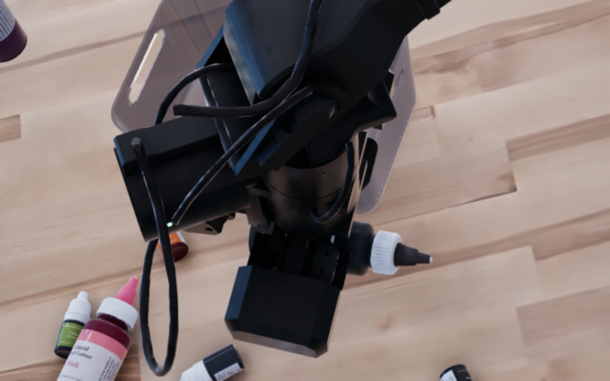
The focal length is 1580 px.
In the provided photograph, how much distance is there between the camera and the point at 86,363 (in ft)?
3.558

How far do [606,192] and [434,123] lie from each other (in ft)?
0.457

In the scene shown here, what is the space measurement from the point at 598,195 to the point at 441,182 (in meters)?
0.112

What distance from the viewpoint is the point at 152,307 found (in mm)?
1135

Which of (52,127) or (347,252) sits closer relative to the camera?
(347,252)

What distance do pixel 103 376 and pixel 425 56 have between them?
33.8 cm

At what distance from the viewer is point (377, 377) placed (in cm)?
106.4

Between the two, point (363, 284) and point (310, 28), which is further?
point (363, 284)

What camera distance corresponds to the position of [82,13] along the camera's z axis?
50.90 inches

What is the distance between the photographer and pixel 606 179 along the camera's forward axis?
109.6 cm

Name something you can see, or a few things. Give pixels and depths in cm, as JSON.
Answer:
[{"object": "small bottle", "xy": [229, 363], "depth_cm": 107.6}, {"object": "pink food coloring bottle", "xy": [101, 335], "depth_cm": 109.3}]

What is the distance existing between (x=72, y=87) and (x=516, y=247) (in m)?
0.389

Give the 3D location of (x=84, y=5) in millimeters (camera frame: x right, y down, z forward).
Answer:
(-180, -151, 1296)

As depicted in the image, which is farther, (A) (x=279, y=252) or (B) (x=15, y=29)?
(B) (x=15, y=29)

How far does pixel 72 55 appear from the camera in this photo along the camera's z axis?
1272 mm

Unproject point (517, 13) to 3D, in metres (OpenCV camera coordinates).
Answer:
(0.159, -0.132, 1.185)

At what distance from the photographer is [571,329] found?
1.047 metres

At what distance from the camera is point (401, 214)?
44.20 inches
